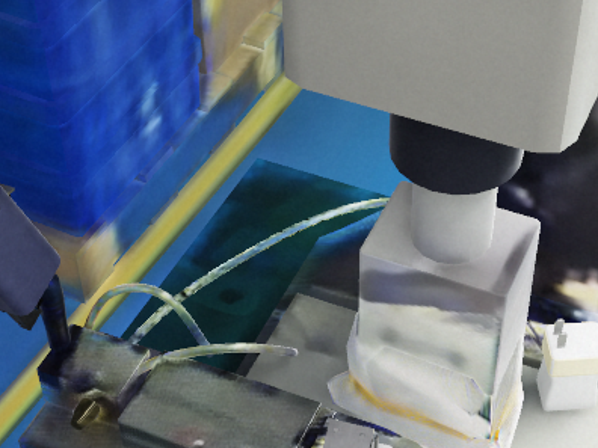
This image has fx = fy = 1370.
distance from camera to the translucent whitish block at (411, 383)? Roughly is fine.
It's 77 centimeters away.
distance from camera to the dark grey metal fixture at (107, 436)? Roughly is fine.
It's 100 centimeters away.
distance from camera to the spot at pixel (425, 56)? Roughly is fine.
It's 57 centimeters away.
distance from camera to the spot at pixel (557, 364)? Roughly is fine.
It's 97 centimeters away.
distance from camera to the spot at pixel (502, 415)? Roughly is fine.
It's 78 centimeters away.
